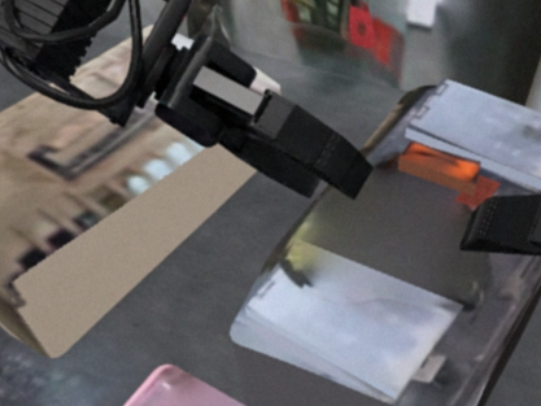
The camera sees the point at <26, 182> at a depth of 57 cm.
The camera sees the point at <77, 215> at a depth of 54 cm.
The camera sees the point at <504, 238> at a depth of 33 cm.
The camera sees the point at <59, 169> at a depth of 58 cm.
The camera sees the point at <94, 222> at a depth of 54 cm.
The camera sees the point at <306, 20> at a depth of 77 cm.
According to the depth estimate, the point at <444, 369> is 40 cm from the camera.
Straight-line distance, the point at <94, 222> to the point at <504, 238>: 35 cm.
